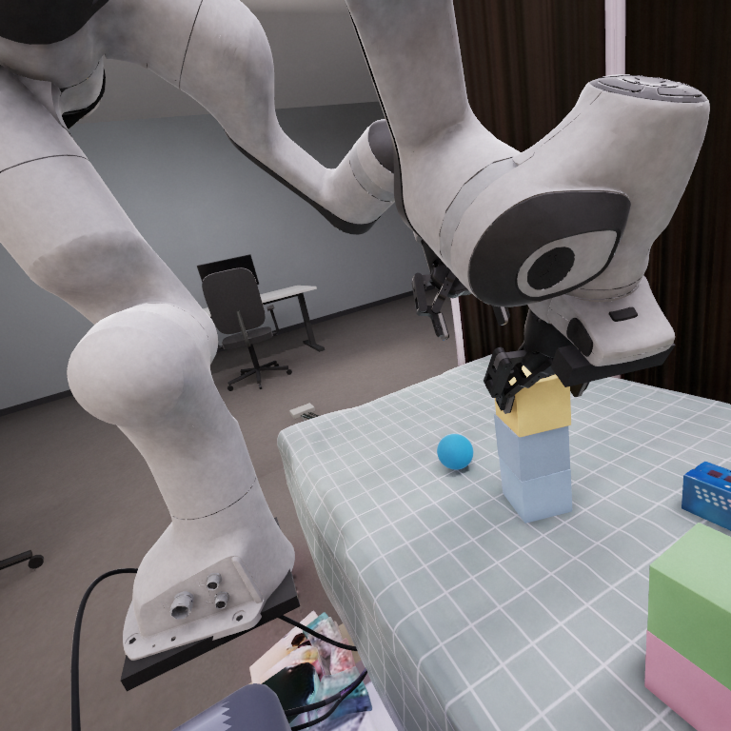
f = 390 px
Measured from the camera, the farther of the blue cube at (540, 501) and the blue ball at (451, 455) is the blue ball.
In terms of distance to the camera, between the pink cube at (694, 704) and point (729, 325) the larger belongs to point (729, 325).
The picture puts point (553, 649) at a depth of 15.1 inches.
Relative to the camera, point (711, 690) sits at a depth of 11.2 inches.
